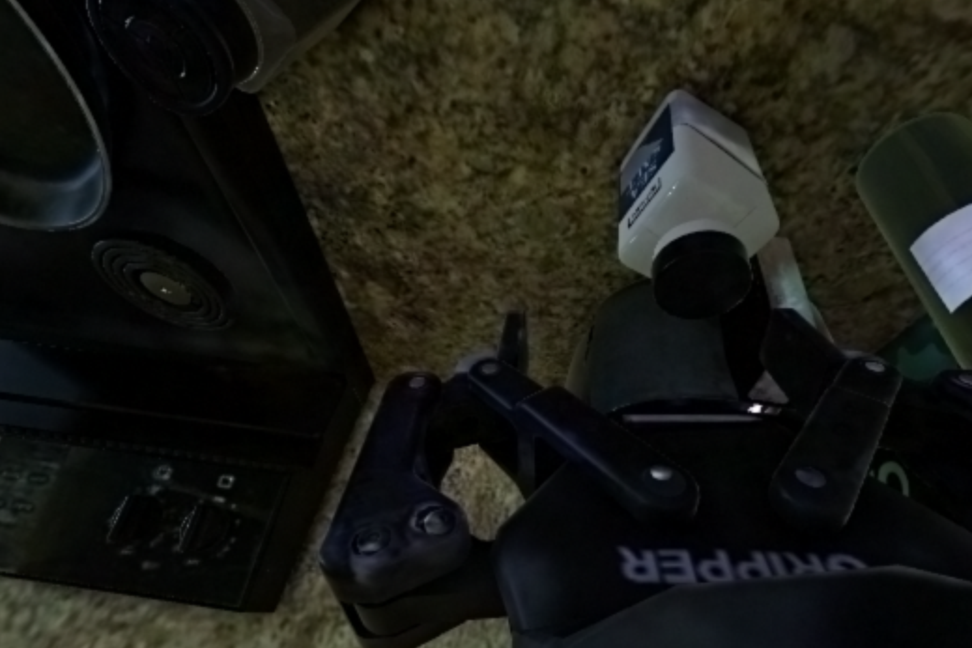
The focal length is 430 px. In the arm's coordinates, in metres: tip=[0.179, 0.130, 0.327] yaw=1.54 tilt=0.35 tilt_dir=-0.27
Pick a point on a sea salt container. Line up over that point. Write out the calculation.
Sea salt container: at (664, 221)
Where the gripper would land: (632, 72)
Error right in the image ≈ 0.022 m
Error up in the image ≈ -0.034 m
Image right, in the arm's axes = (cos(yaw), sin(yaw)) = (cos(1.54), sin(1.54)) = (0.031, 1.000)
Image up, in the arm's axes = (-sin(yaw), cos(yaw)) = (-1.000, 0.031)
Move = error right × image right + error up × image up = 0.022 × (0.031, 1.000) + (-0.034) × (-1.000, 0.031) = (0.035, 0.021) m
Target = tip + move = (0.179, 0.130) + (0.035, 0.021) = (0.214, 0.151) m
Distance to move = √(0.035² + 0.021²) = 0.041 m
Already lined up (within 0.02 m)? 0.041 ≥ 0.02, so no
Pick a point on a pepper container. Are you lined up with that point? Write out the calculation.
Pepper container: at (165, 25)
Where the gripper would land: (632, 72)
Error right in the image ≈ -0.203 m
Error up in the image ≈ 0.075 m
Image right, in the arm's axes = (cos(yaw), sin(yaw)) = (cos(1.54), sin(1.54)) = (0.031, 1.000)
Image up, in the arm's axes = (-sin(yaw), cos(yaw)) = (-1.000, 0.031)
Move = error right × image right + error up × image up = -0.203 × (0.031, 1.000) + 0.075 × (-1.000, 0.031) = (-0.081, -0.201) m
Target = tip + move = (0.179, 0.130) + (-0.081, -0.201) = (0.098, -0.071) m
Distance to move = √((-0.081)² + (-0.201)²) = 0.217 m
Lined up (within 0.02 m)? 0.217 ≥ 0.02, so no
